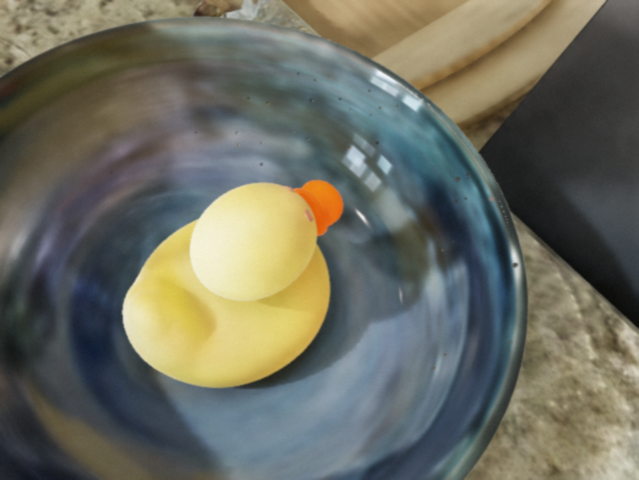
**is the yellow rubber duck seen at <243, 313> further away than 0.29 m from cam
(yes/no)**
No.

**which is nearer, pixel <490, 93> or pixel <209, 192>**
Pixel <209, 192>.

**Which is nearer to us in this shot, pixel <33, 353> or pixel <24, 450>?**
Pixel <24, 450>.

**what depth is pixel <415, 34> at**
0.436 m.

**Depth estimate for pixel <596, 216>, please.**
0.287 m.

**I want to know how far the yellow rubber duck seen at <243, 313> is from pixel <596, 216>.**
0.198 m.

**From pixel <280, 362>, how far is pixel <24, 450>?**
0.081 m.

